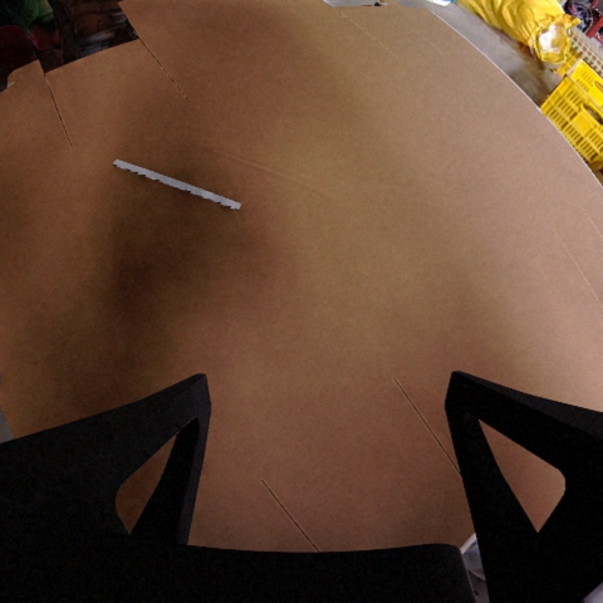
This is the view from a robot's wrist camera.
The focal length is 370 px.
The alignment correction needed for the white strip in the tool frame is 11 cm left and 5 cm up.
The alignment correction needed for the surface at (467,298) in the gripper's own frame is 14 cm right and 5 cm down.
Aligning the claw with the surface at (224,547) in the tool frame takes 6 cm left and 16 cm down.
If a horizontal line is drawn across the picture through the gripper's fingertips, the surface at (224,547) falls below it.
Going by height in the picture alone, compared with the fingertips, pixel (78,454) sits lower.
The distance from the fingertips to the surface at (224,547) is 17 cm.
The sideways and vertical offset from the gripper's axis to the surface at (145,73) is 18 cm left and 17 cm up.
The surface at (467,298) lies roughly 25 cm from the fingertips.
